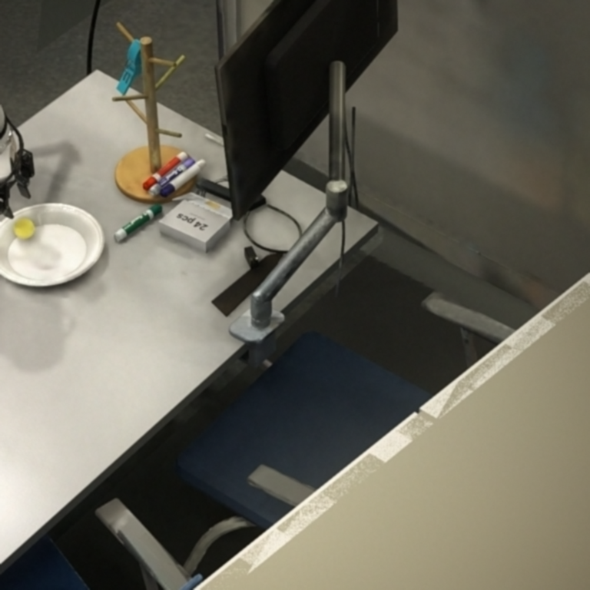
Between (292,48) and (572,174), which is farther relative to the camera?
(572,174)

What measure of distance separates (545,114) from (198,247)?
883 mm

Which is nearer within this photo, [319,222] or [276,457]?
[319,222]

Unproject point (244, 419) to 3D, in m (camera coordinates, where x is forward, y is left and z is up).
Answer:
(3.845, 0.100, -0.247)

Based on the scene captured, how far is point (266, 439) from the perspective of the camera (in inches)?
149.93

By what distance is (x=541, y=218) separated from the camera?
14.335 ft

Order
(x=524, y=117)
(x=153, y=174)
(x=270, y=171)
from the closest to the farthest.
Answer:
(x=270, y=171) → (x=153, y=174) → (x=524, y=117)

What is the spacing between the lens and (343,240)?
372.9cm

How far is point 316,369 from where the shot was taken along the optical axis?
12.918 ft

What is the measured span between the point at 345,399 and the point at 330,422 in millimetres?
68

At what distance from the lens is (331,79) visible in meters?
3.625

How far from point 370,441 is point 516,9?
0.968 metres

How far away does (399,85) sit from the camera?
4418 millimetres

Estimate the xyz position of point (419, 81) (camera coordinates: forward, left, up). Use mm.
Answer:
(4365, -282, 484)

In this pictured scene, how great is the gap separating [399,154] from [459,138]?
21.3cm

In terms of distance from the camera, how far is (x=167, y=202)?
3.864m

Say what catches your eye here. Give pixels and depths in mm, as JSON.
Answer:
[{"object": "blue clip", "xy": [135, 55], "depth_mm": 3701}, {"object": "white marker", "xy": [178, 180], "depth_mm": 3863}, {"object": "dark flat strip", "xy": [265, 265], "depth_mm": 3738}, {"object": "wooden stand", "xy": [140, 172], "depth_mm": 3907}, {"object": "small white box", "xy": [207, 230], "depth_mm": 3765}]

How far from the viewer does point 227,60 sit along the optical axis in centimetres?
334.9
